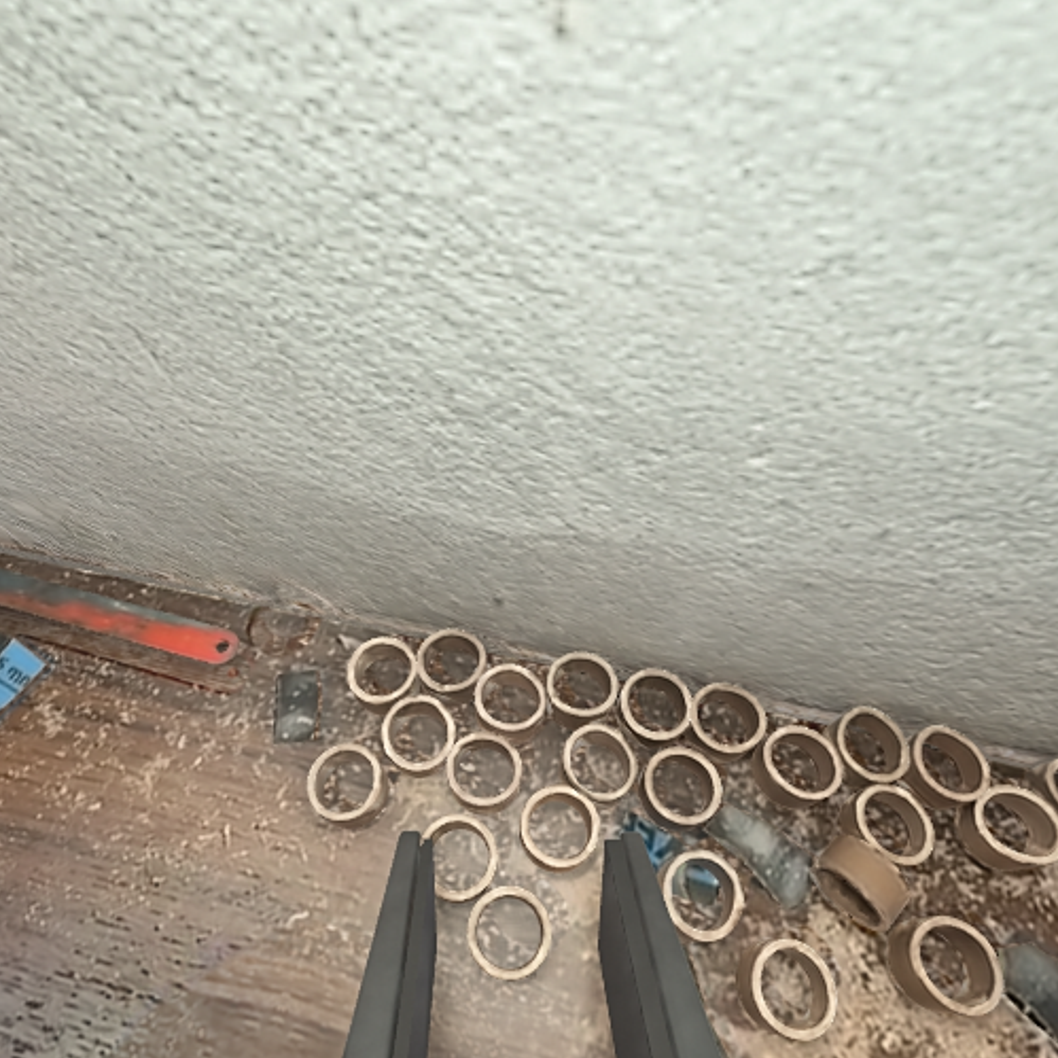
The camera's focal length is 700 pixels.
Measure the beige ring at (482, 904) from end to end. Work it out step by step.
Actual size ~ 2.0 cm
Edges: (477, 901), (540, 964)
Apparent size = sqrt((540 - 477)**2 + (964 - 901)**2) = 89 px
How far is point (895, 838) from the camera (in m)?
0.19
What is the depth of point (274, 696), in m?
0.21
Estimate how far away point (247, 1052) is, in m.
0.17
